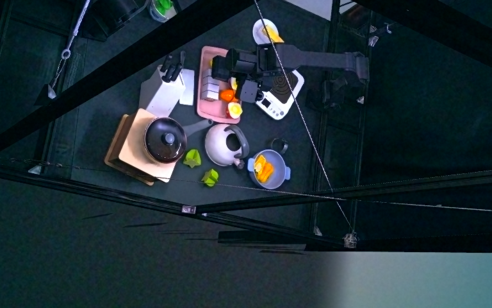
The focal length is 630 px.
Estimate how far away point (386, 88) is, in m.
2.156
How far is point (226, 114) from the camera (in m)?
1.868
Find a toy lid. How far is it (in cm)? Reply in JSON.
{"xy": [168, 142], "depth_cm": 157.6}
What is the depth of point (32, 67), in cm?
158.8
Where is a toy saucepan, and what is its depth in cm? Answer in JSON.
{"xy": [189, 129], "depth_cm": 164.6}
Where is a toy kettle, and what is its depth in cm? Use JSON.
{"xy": [219, 142], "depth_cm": 178.8}
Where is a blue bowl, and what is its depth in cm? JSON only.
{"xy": [283, 170], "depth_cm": 191.7}
